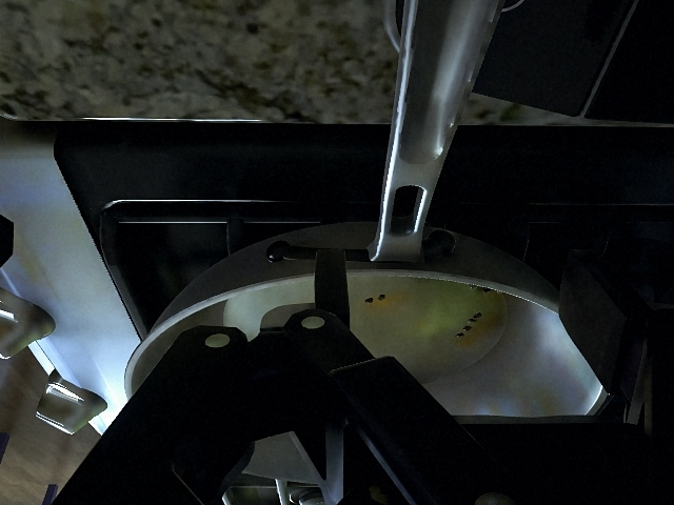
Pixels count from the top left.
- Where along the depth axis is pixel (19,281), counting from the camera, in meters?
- The camera is 0.373 meters from pixel (19,281).
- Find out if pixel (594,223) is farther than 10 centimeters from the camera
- yes
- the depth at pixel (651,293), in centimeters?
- It's 41.5 centimeters away.
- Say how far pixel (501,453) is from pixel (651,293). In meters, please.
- Around 0.374 meters.
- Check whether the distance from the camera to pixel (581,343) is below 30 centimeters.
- yes
